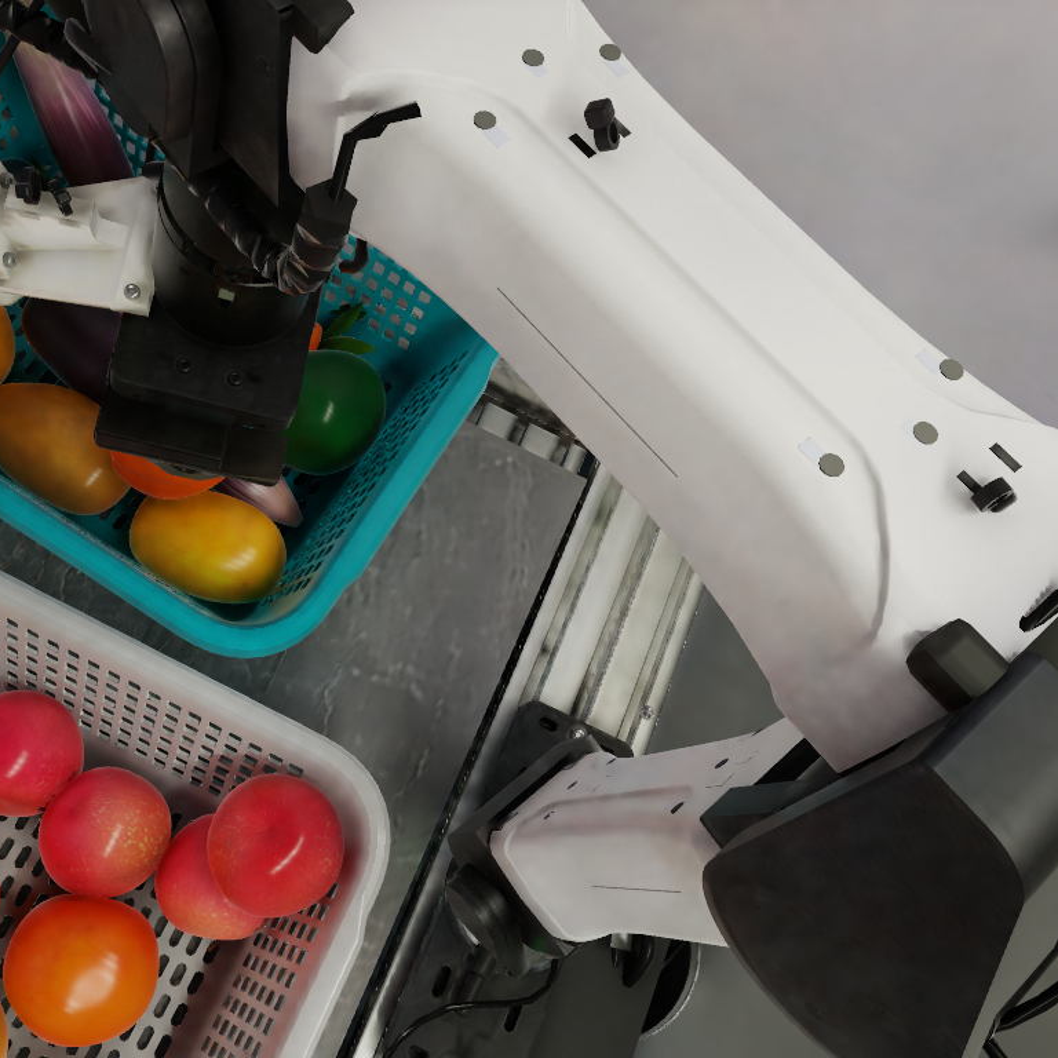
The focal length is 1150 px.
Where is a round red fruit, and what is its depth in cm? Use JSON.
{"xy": [269, 830], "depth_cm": 49.8}
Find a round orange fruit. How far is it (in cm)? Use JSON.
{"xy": [90, 993], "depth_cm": 50.8}
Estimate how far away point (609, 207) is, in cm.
21.8
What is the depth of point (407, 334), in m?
0.68
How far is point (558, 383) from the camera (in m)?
0.24
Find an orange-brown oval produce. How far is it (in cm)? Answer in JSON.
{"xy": [28, 416], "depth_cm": 59.5}
